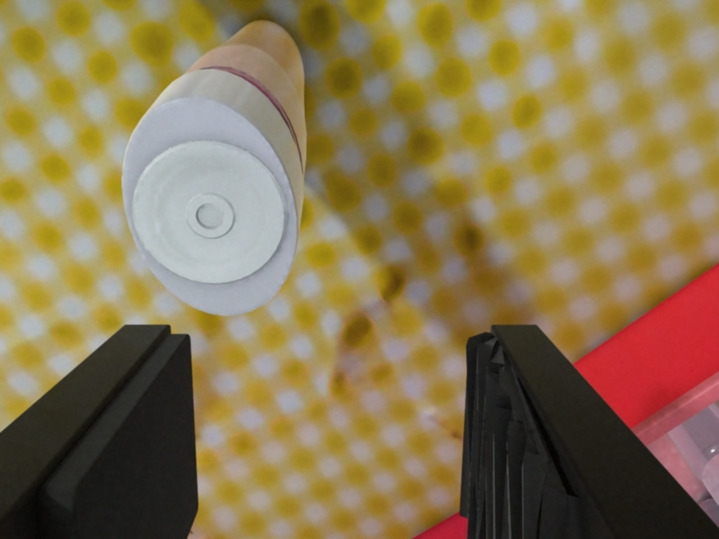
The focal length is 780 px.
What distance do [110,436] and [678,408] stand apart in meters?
0.215

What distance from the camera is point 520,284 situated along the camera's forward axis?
0.315 meters

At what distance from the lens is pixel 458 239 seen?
30.6cm

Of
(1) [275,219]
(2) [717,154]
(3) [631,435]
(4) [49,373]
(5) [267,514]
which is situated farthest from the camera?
(5) [267,514]

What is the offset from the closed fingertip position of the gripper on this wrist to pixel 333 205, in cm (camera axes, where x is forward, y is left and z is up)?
(18.7, 0.6, 4.6)

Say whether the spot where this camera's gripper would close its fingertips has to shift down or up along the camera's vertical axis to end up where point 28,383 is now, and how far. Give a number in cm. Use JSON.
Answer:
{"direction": "down", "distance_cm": 2.6}

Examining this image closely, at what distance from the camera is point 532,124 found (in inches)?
11.36

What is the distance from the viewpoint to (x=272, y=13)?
26.9cm

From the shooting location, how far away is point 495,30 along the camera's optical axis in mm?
275

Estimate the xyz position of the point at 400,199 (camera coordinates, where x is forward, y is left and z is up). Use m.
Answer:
(0.299, -0.016, 0.027)

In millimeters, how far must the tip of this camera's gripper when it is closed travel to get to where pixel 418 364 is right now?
220

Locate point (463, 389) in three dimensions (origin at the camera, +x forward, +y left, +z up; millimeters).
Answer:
(334, -45, -51)

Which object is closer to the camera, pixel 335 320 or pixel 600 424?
pixel 600 424

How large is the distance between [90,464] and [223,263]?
0.082 meters

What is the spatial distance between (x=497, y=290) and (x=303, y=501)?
0.133 meters

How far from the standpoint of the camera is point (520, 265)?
31.2cm

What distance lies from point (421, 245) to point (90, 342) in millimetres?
140

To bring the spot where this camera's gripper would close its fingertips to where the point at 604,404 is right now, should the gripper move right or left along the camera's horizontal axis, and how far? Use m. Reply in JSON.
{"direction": "right", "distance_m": 0.029}

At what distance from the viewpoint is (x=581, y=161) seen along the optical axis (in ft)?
0.968

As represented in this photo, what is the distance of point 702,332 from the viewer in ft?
0.923

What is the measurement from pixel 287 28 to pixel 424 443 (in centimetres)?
18.4

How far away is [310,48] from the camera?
0.275 metres

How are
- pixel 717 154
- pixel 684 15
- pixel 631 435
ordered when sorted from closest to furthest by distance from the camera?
pixel 631 435 → pixel 684 15 → pixel 717 154

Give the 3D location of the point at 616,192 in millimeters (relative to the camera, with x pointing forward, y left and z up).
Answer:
(301, -99, 30)

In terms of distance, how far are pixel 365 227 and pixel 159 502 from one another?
21.7 cm

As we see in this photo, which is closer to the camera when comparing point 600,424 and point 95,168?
point 600,424
